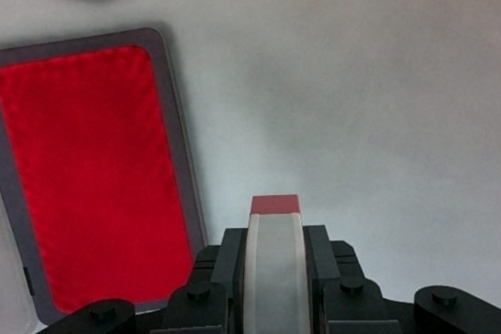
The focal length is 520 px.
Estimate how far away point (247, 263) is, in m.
0.130
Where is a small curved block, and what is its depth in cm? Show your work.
Location: (285, 312)
Endpoints: (242, 296), (309, 294)
Size in the image = √((309 - 242)² + (296 - 294)²) = 67 px
Real size ≈ 1.6 cm
Distance = focal length × real size / size in the image = 520 × 1.6 / 67 = 12.4 cm
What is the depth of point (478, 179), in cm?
23.6
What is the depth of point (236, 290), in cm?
11.8
